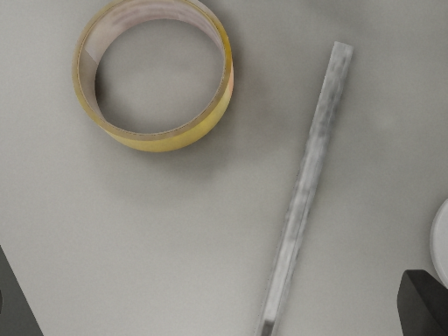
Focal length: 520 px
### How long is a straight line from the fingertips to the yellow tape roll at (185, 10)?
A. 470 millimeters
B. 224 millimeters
B

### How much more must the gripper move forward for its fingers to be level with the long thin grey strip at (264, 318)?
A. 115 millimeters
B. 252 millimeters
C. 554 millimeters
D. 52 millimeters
A

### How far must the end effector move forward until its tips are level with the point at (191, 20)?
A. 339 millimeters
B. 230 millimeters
B

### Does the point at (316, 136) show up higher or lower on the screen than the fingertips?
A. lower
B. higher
B

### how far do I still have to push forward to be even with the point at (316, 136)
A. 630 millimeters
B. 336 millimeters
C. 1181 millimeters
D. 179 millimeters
D

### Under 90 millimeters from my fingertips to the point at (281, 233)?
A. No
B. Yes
A

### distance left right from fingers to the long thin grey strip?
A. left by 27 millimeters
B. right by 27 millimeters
B

